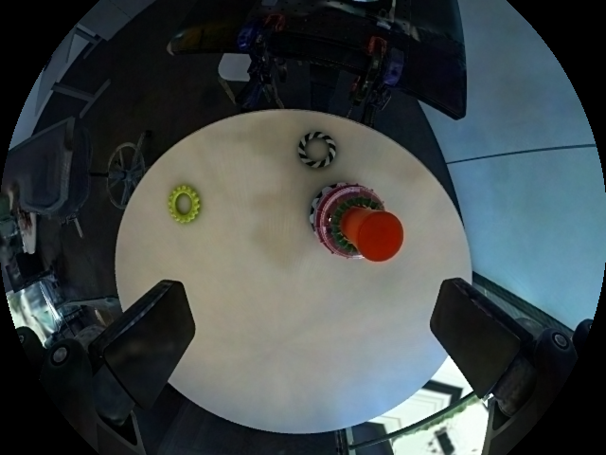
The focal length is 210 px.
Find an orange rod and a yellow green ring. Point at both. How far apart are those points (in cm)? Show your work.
Orange rod: at (366, 233), depth ~ 15.4 cm
Yellow green ring: at (175, 191), depth ~ 33.4 cm
Offset in the image plane ~ 29.1 cm
Depth offset = 33.4 - 15.4 = 18.0 cm
Total distance = sqrt(offset in the image plane**2 + depth offset**2) = sqrt(29.1**2 + 18.0**2) = 34.2 cm
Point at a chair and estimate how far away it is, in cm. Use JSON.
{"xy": [72, 167], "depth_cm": 63.8}
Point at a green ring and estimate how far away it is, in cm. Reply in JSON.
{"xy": [348, 203], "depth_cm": 21.2}
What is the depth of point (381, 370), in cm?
40.3
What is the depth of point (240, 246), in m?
0.359
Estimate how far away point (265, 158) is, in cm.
33.3
